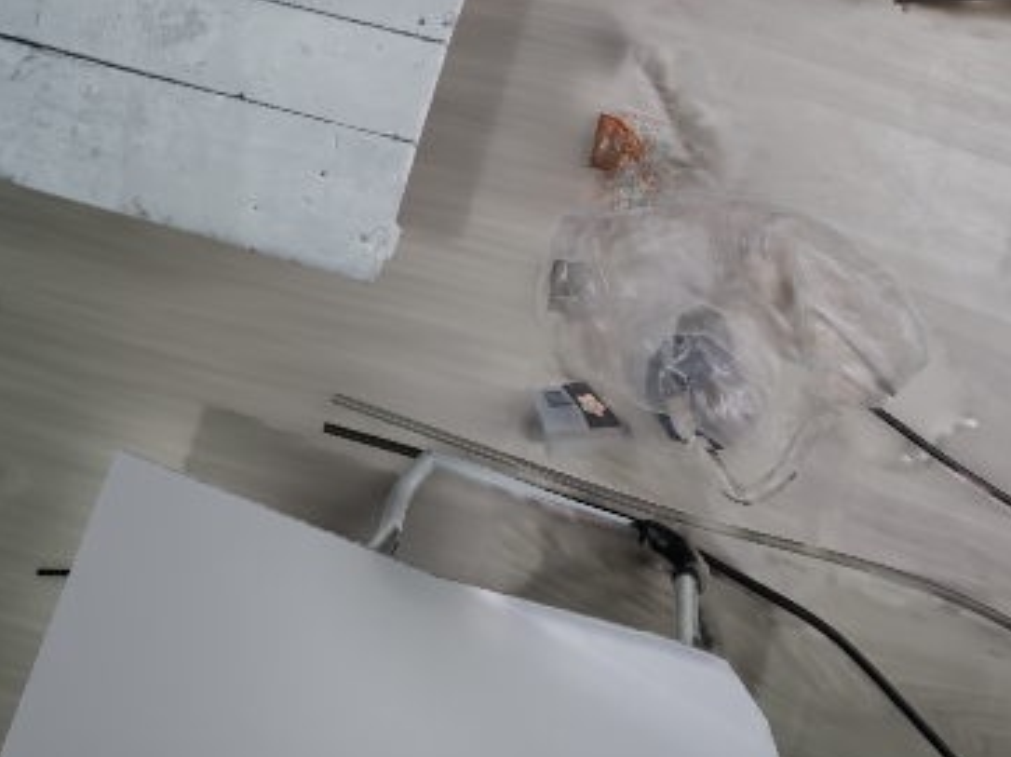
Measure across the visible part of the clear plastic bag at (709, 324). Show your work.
True span: about 24.7 cm
Edges: (639, 407), (806, 213)
Span in the image = sqrt((806 - 639)^2 + (407 - 213)^2) = 256 px
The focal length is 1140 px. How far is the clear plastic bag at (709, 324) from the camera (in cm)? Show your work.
Distance from the camera = focal length * true span / span in the image = 1140 * 24.7 / 256 = 110.0 cm
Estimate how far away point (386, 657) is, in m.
0.94
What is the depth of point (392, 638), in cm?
93.8
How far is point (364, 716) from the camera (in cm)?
92.9
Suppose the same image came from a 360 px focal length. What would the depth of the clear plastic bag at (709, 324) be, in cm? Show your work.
Distance from the camera = focal length * true span / span in the image = 360 * 24.7 / 256 = 34.7 cm
